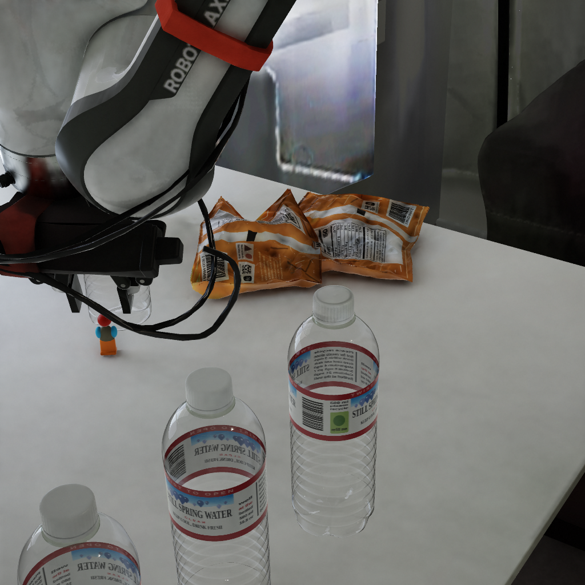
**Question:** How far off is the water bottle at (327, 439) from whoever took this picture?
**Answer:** 0.705 metres

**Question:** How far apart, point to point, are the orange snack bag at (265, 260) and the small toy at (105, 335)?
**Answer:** 0.195 metres

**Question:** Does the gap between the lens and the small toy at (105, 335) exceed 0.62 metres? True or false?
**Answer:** True

